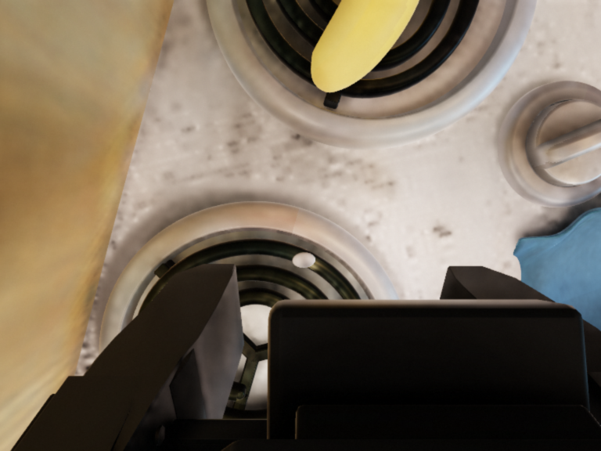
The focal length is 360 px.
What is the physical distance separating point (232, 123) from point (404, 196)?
0.083m

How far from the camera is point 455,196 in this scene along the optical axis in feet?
0.527

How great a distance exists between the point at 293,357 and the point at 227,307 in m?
0.053

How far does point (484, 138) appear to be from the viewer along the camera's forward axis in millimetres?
159

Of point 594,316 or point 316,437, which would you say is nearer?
point 316,437

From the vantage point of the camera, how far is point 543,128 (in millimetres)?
147

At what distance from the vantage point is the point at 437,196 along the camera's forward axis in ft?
0.527

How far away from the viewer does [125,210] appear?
160 millimetres

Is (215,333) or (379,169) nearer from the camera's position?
(215,333)

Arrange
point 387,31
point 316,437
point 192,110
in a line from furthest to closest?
point 192,110, point 387,31, point 316,437

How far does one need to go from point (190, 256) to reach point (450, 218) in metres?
0.114

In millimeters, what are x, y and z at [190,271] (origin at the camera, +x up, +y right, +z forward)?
(-10, -24, 79)

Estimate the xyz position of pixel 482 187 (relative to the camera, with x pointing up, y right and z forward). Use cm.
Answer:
(1.7, 8.1, 16.0)

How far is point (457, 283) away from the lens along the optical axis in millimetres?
77

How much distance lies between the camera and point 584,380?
0.080 ft

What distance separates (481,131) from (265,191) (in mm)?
99

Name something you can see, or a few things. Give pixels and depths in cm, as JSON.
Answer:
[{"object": "yellow banana", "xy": [362, 20], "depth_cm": 11.3}, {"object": "stove knob", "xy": [574, 128], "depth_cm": 14.7}]

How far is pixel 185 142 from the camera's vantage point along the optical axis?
15.8 cm
